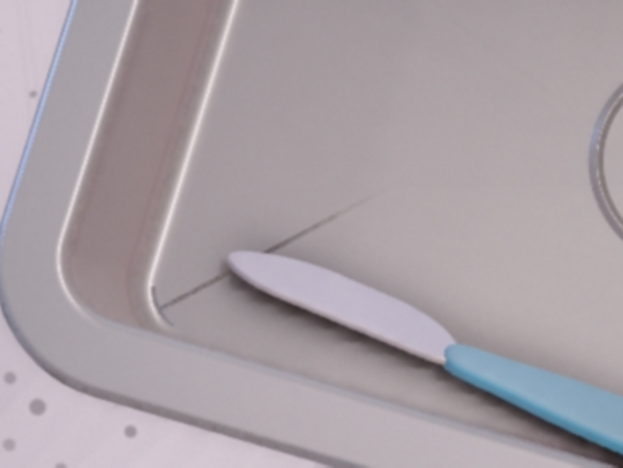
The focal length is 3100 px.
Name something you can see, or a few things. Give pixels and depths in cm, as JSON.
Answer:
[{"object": "utensil", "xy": [567, 402], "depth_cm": 67.0}]

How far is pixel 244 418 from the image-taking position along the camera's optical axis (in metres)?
0.605

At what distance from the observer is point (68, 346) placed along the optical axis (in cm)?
60.7

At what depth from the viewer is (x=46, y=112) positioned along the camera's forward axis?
616 millimetres

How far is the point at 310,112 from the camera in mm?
689

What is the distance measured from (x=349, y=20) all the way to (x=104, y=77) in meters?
0.092

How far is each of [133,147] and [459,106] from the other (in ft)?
0.272

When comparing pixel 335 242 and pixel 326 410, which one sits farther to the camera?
pixel 335 242

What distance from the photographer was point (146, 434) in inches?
23.91

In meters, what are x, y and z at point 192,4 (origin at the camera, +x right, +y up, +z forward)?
(-0.026, 0.049, 0.668)

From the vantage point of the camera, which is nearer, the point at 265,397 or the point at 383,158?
the point at 265,397

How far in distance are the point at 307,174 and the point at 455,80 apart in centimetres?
3.9

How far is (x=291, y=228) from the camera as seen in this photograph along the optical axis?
684mm

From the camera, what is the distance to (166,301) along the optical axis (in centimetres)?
68.0

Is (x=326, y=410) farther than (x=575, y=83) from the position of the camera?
No

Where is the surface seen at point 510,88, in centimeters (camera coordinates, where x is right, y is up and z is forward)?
(4.4, 3.2, 69.1)

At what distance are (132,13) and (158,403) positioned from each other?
0.079 metres

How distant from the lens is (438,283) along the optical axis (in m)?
0.683
